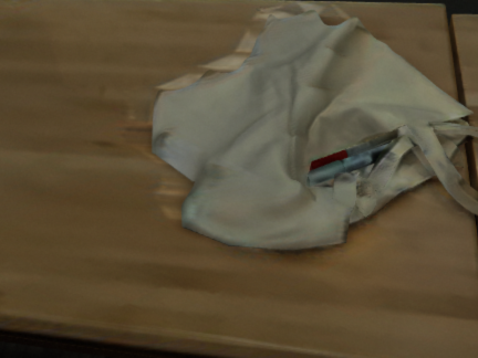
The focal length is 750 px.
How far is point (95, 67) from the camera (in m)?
1.115
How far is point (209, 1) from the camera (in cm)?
120.8
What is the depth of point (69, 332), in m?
0.803
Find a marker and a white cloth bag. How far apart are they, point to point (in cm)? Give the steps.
Marker: at (363, 160), depth: about 88.1 cm
White cloth bag: at (245, 195), depth: about 85.0 cm
Gap in the image plane: about 14.7 cm
Depth gap = 88.1 - 85.0 = 3.1 cm
Total distance = sqrt(gap in the image plane^2 + depth gap^2) = sqrt(14.7^2 + 3.1^2) = 15.0 cm
